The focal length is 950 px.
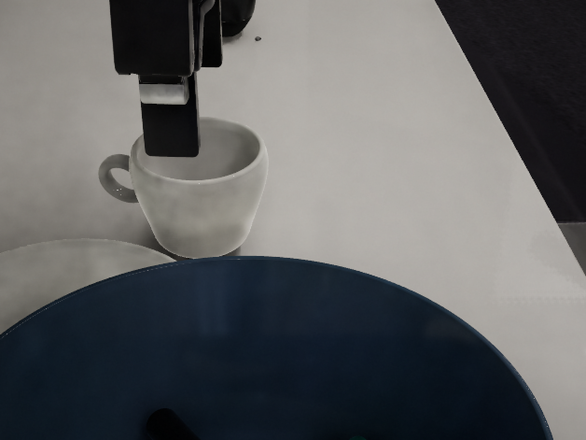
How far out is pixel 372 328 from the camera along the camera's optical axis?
32.8cm

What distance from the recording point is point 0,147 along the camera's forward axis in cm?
54.4

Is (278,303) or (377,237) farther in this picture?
(377,237)

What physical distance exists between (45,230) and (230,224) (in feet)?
0.338

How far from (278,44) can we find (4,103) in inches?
7.82

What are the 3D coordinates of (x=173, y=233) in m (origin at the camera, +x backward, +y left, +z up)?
(-0.431, 0.055, -0.006)

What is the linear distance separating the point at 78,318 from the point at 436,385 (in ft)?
0.398

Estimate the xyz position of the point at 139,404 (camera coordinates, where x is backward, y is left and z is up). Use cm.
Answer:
(-33.3, 5.4, -6.5)

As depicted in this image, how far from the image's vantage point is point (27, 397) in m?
0.303

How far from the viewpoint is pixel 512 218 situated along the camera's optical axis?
0.486m

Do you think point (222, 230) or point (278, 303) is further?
point (222, 230)

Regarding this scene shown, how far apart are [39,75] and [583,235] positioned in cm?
161.6

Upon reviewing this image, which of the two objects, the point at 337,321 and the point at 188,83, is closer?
the point at 337,321

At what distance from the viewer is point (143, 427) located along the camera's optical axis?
1.098ft

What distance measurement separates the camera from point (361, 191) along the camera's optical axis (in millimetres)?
507

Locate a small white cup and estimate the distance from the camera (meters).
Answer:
(204, 203), 0.415 meters

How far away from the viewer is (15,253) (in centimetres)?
42.4

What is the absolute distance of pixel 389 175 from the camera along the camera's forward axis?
0.522m
